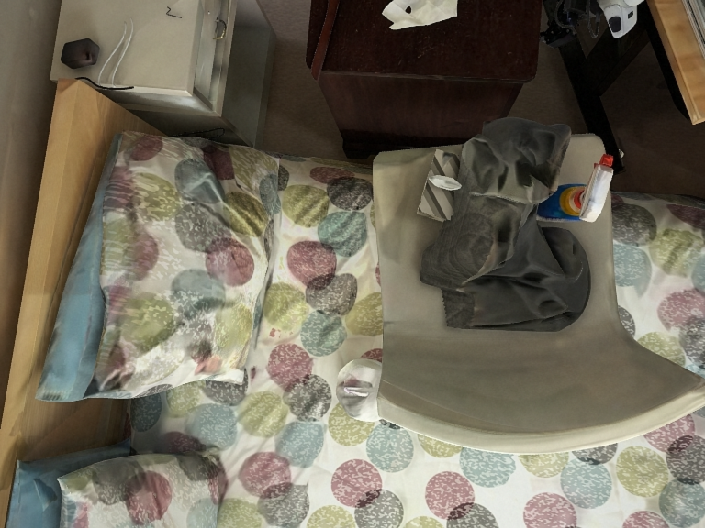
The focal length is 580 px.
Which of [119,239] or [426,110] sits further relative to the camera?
[426,110]

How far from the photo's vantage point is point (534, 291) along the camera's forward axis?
1063 mm

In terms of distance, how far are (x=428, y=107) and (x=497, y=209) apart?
0.629m

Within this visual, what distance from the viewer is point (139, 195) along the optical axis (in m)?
1.383

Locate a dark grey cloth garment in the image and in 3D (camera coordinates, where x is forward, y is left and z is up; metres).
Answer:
(509,282), at (1.076, -0.288, -0.035)

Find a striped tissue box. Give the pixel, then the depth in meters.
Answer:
(442, 186), 0.973 meters

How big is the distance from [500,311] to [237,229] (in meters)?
0.714

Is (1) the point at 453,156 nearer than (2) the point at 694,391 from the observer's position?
No

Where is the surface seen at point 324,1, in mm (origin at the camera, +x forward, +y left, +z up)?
(1254, 60, 564)

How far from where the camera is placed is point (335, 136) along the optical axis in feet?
6.712

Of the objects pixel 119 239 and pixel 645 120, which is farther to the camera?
pixel 645 120

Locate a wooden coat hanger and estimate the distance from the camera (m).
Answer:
[329,17], 1.239 m

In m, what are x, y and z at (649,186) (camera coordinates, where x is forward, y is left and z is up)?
(1.924, -0.978, 0.255)

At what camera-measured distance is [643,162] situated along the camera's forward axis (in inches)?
75.98

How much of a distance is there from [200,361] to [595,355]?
896 mm

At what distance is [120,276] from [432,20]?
895 millimetres

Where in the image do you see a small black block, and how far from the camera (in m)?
(83, 55), 1.369 m

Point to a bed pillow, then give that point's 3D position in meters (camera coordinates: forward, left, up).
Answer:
[173,189], at (1.408, 0.430, 0.180)

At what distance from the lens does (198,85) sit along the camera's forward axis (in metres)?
1.501

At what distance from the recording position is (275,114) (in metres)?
2.073

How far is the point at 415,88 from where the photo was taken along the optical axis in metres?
1.355

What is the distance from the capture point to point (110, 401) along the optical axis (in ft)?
5.569
